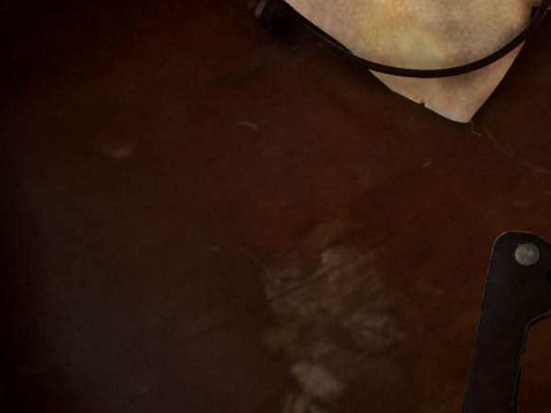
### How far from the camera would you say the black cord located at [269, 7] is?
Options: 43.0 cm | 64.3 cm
43.0 cm

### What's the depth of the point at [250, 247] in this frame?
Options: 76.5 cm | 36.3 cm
36.3 cm

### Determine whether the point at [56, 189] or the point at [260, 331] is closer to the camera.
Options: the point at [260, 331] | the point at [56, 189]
the point at [260, 331]

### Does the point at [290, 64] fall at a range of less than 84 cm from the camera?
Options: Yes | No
Yes

